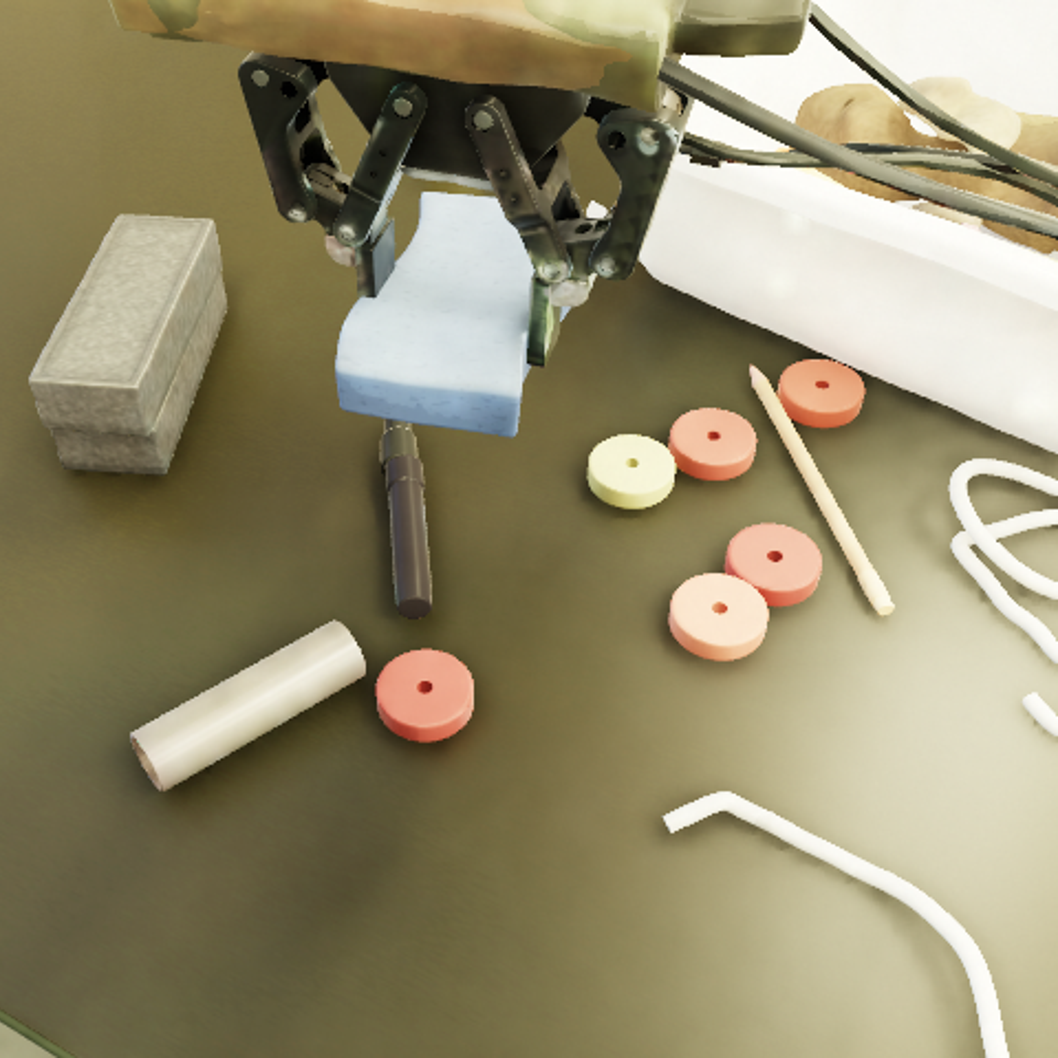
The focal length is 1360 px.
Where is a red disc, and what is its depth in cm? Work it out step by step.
Position in the image: (728, 439)
Edges: (668, 444), (756, 444)
Apparent size = 756 − 668 = 88 px
Real size ≈ 3.7 cm
Depth = focal length × real size / apparent size = 1360 × 3.7 / 88 = 57.2 cm
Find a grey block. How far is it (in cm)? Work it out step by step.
Position in the image: (117, 360)
Edges: (72, 299), (186, 349)
Apparent size = √((186 − 72)² + (349 − 299)²) = 124 px
Real size ≈ 5.6 cm
Depth = focal length × real size / apparent size = 1360 × 5.6 / 124 = 61.4 cm
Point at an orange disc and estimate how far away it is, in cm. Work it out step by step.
Position in the image: (721, 620)
Edges: (670, 607), (766, 627)
Apparent size = √((766 − 670)² + (627 − 607)²) = 98 px
Real size ≈ 3.7 cm
Depth = focal length × real size / apparent size = 1360 × 3.7 / 98 = 51.3 cm
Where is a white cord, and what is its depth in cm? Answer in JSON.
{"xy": [818, 849], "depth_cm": 46.0}
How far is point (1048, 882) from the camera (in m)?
0.451
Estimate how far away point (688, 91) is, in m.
0.290
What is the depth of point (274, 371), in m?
0.665
